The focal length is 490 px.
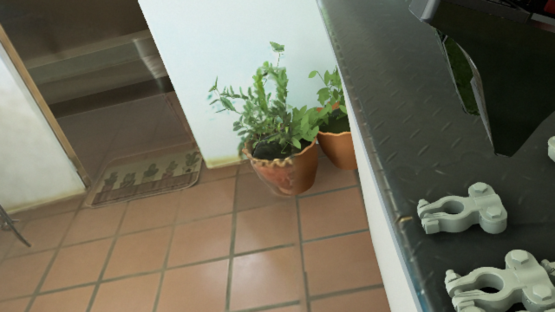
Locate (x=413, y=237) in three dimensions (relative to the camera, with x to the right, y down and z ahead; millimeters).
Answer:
(108, 65, 393)

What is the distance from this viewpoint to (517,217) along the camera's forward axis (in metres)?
0.385

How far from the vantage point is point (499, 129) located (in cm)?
28.8

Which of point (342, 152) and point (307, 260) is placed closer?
point (307, 260)

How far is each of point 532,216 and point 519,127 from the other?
0.127 meters

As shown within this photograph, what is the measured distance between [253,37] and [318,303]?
1.134 m

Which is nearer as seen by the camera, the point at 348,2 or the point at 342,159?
the point at 348,2

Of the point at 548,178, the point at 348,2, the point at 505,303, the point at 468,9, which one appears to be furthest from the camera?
the point at 348,2

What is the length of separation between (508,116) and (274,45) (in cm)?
180.8

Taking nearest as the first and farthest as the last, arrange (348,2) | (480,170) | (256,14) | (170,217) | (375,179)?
(480,170) < (375,179) < (348,2) < (256,14) < (170,217)

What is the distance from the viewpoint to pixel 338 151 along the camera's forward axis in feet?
6.811

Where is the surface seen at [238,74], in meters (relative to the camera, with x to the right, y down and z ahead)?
(-0.172, -0.366, 2.199)

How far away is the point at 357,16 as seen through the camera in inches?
33.55

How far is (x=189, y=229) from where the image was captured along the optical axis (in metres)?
2.091

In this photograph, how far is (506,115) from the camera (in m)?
0.281

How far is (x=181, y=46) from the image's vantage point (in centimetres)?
212.2

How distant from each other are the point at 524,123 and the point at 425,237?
0.137 meters

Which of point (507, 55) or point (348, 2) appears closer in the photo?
point (507, 55)

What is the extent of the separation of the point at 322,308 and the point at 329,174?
0.725 m

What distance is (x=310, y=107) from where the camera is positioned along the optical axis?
229.8 cm

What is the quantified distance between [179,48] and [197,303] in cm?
107.1

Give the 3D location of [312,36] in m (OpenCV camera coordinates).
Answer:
(0.151, -0.512, 2.114)

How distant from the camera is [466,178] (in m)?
0.437
